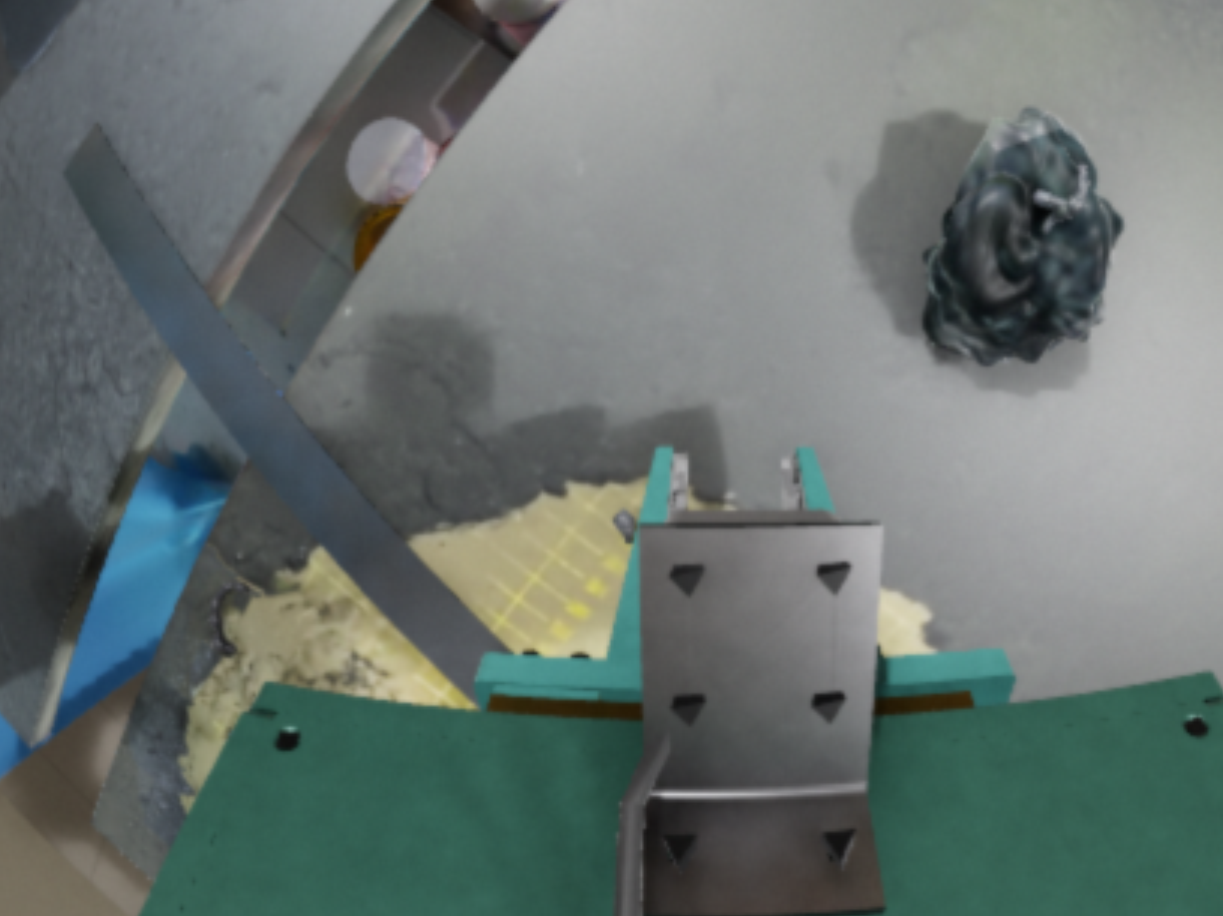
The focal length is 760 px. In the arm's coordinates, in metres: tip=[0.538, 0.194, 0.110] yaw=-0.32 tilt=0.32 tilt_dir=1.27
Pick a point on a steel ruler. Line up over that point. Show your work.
Steel ruler: pixel (428, 611)
Spot straight below the gripper: (731, 457)
Error right in the image: about -0.097 m
Error up in the image: about -0.053 m
Image right, in the arm's axes = (cos(yaw), sin(yaw)) = (cos(-0.32), sin(-0.32)) = (0.949, -0.315)
Image up, in the arm's axes = (-sin(yaw), cos(yaw)) = (0.315, 0.949)
Move = error right * image right + error up * image up = -0.097 * (0.949, -0.315) + (-0.053) * (0.315, 0.949) = (-0.109, -0.020) m
New position = tip + move = (0.538, 0.194) + (-0.109, -0.020) = (0.429, 0.174) m
Distance to move = sqrt((-0.109)^2 + (-0.020)^2) = 0.111 m
Lined up already (within 0.02 m)? 0.111 >= 0.02, so no
